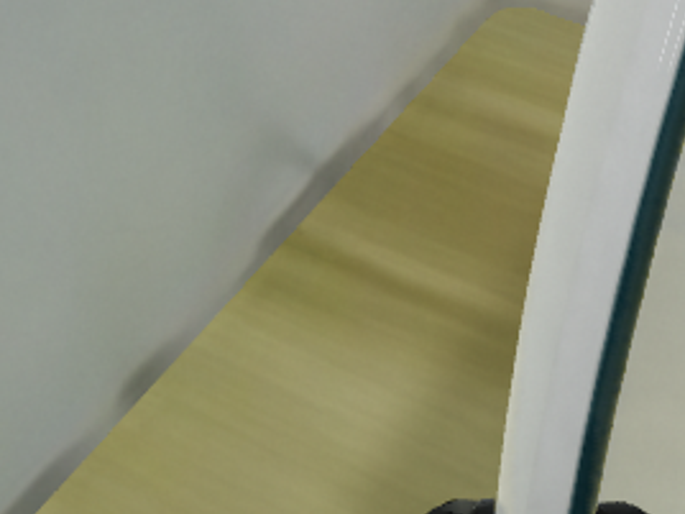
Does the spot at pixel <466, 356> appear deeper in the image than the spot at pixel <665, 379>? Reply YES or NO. YES
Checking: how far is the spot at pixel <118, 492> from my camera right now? 309 millimetres
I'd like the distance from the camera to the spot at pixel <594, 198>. 97 millimetres
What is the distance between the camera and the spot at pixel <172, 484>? 308 millimetres
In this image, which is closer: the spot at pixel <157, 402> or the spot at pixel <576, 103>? the spot at pixel <576, 103>
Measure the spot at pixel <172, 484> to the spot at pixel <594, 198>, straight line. 220 millimetres
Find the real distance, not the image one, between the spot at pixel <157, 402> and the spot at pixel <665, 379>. 171 millimetres
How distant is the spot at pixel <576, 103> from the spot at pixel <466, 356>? 215 millimetres
